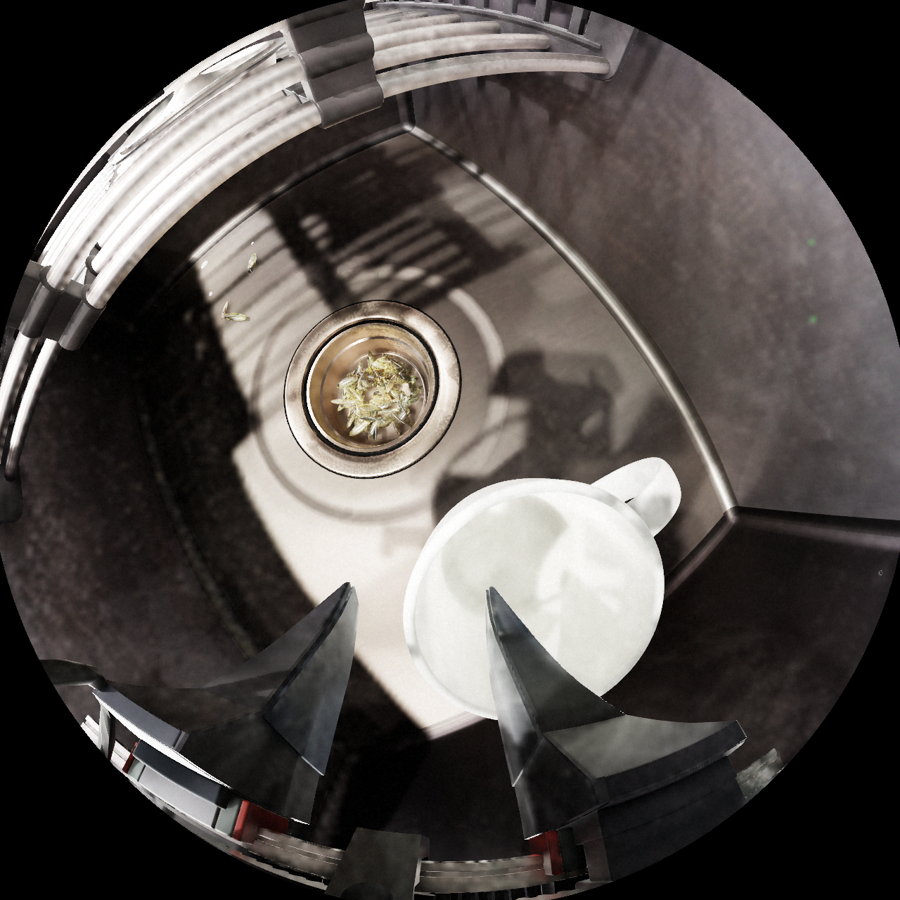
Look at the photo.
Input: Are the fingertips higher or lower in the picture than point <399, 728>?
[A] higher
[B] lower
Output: [A] higher
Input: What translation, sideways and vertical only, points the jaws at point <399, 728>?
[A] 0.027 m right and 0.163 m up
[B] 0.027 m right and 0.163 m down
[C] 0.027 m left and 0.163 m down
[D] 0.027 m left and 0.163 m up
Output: [C] 0.027 m left and 0.163 m down
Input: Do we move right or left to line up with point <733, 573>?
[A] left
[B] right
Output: [B] right
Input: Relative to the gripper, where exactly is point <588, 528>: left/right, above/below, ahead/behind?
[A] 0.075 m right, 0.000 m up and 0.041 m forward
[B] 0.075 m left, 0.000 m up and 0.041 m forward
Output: [A] 0.075 m right, 0.000 m up and 0.041 m forward
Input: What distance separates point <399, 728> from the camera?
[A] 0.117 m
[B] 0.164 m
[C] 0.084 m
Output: [B] 0.164 m
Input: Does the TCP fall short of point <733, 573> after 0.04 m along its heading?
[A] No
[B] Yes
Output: [A] No
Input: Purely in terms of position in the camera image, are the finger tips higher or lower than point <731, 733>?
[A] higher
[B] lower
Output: [A] higher
